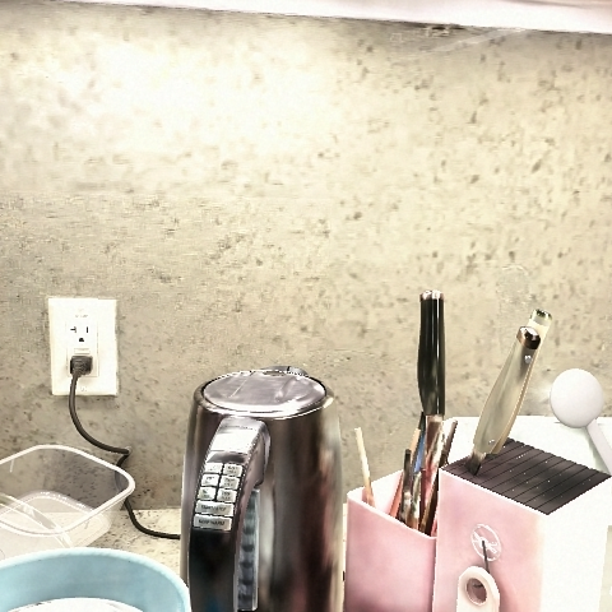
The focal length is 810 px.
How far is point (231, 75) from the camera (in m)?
0.878
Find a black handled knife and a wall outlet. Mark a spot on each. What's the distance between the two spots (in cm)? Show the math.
Black handled knife: at (432, 399), depth: about 72.3 cm
Wall outlet: at (73, 316), depth: about 90.8 cm
Difference in the image plane: about 39.9 cm
Depth difference = 90.8 - 72.3 = 18.5 cm
Total distance = sqrt(difference in the image plane^2 + depth difference^2) = sqrt(39.9^2 + 18.5^2) = 44.0 cm
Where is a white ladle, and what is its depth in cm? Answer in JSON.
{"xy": [580, 395], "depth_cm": 95.5}
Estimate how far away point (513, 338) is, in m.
1.003
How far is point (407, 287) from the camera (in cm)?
96.6
